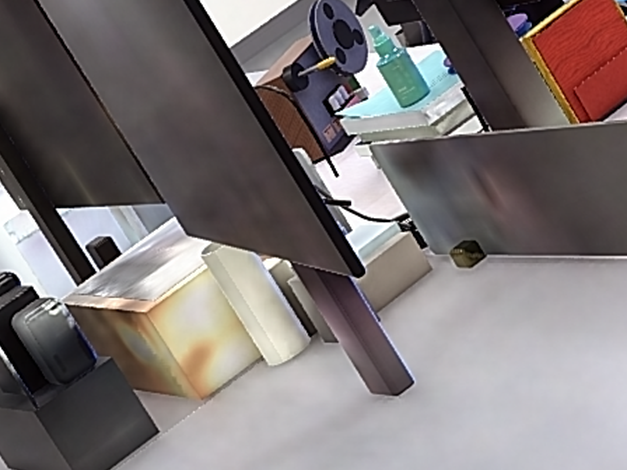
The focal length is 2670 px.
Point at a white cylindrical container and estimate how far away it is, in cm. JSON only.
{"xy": [277, 329], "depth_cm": 322.2}
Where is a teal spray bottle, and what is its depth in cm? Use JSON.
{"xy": [403, 86], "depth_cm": 359.7}
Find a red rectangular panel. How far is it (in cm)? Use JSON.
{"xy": [567, 41], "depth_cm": 336.9}
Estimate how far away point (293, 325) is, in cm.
323.1
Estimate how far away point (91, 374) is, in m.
3.237
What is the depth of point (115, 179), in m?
3.397
